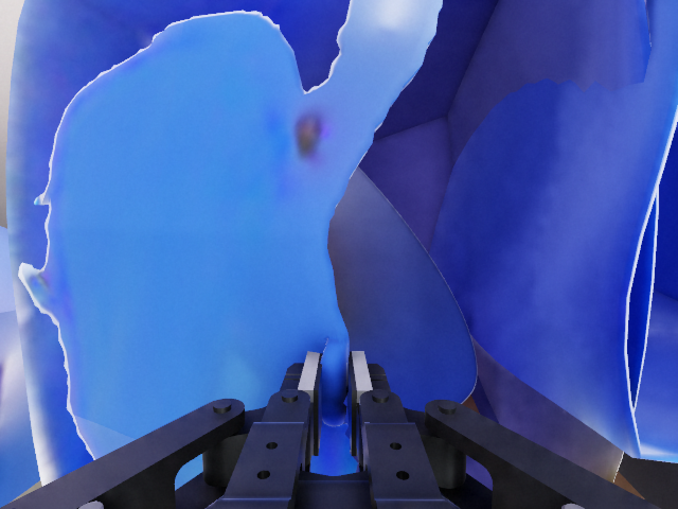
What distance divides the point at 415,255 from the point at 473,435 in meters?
0.461

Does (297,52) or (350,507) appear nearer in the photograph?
(350,507)

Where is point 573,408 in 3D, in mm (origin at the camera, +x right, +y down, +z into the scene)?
(174, 114, 280)

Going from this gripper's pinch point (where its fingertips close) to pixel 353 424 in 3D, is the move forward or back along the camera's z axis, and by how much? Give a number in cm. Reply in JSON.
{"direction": "back", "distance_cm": 3.0}

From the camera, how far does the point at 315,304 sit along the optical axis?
0.149 m

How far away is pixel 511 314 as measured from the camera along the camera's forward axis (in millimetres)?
409

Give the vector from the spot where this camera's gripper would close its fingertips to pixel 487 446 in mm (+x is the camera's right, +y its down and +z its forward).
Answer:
(36, -5, -60)

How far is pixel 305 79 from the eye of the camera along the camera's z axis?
0.614m

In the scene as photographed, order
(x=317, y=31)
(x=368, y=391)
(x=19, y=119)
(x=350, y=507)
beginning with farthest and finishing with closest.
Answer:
1. (x=317, y=31)
2. (x=19, y=119)
3. (x=368, y=391)
4. (x=350, y=507)

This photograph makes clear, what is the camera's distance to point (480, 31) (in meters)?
0.633

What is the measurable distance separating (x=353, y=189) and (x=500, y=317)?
0.839 ft

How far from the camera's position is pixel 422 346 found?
55.3 cm

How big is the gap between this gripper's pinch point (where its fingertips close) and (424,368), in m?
0.443

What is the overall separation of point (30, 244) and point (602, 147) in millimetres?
497

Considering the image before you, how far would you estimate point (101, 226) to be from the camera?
19.1 cm

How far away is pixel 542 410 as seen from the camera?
42.4 cm

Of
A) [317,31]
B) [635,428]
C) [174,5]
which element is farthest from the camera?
[317,31]

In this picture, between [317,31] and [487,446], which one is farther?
[317,31]

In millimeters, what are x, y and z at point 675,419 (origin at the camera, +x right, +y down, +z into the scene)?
(264, 130, 297)

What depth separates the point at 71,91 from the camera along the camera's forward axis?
0.366 meters

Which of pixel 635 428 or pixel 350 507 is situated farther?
pixel 635 428

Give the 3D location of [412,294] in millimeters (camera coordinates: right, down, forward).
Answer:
(106, 57, 546)

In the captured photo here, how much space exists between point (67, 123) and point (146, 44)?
0.856ft

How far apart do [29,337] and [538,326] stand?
1.513 feet

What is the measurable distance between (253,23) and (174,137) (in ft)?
0.207

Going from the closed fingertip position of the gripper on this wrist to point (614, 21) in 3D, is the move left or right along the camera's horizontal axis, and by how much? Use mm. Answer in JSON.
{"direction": "right", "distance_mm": 198}

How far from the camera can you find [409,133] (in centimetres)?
100.4
